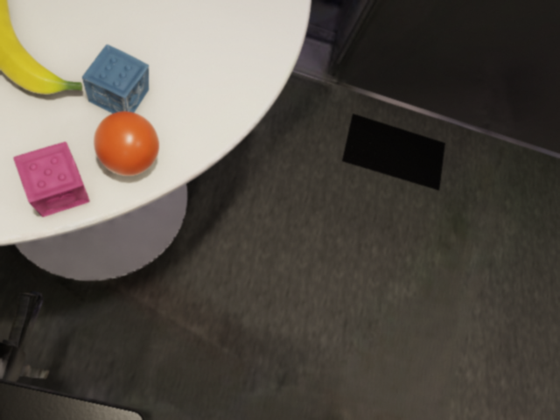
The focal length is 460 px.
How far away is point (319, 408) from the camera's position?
1541mm

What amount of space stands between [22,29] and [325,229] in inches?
51.70

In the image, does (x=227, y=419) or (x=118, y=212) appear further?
(x=227, y=419)

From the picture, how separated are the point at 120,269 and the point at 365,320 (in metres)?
0.882

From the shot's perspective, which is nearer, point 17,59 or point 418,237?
point 17,59

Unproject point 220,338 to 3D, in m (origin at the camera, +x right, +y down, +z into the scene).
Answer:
(-0.199, 0.431, 1.541)

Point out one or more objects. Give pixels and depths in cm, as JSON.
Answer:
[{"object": "orange toy fruit", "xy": [122, 134], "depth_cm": 49.3}, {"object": "pink cube", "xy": [59, 181], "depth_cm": 48.1}, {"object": "blue cube", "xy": [102, 84], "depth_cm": 52.6}, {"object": "yellow toy banana", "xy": [40, 81], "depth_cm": 53.3}]

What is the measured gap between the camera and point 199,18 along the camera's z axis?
0.650 metres

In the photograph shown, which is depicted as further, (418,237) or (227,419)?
(418,237)

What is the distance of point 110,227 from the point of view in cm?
156.4

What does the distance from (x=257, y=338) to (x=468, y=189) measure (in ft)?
3.638

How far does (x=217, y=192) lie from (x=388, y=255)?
2.299ft

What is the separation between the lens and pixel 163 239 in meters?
1.594

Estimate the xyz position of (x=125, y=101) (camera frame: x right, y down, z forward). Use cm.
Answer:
(-18.0, -12.6, 53.3)

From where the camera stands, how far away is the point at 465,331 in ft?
5.754

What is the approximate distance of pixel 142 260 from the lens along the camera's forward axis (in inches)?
61.18

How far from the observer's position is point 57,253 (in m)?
1.499

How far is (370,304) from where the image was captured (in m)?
1.701
